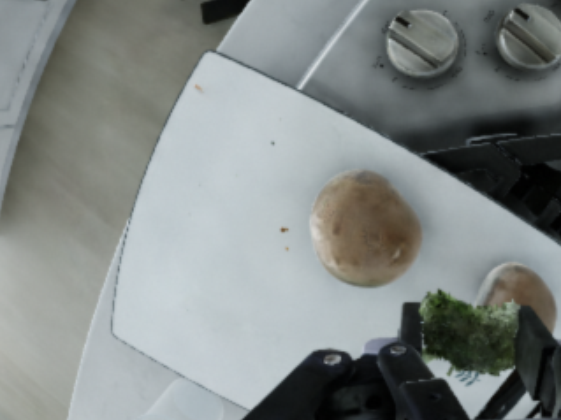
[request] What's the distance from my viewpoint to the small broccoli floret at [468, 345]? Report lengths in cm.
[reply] 13.4
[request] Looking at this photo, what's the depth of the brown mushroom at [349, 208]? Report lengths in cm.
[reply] 19.5
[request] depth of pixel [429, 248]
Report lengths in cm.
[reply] 23.4
